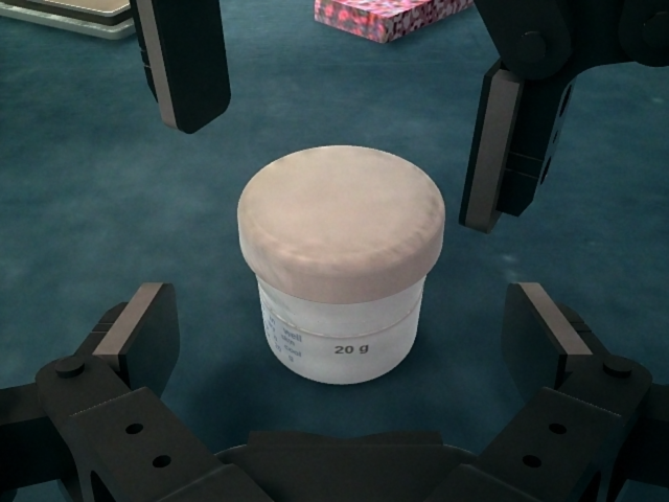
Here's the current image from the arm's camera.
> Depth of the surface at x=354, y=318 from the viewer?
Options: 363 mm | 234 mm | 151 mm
151 mm
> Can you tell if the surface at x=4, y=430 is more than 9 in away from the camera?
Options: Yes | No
No
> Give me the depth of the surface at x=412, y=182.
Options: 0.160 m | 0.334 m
0.160 m
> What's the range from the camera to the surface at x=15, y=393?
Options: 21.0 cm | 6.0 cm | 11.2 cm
11.2 cm
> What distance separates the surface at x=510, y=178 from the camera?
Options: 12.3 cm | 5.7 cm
12.3 cm
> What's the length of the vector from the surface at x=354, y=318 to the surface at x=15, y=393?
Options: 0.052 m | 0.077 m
0.077 m
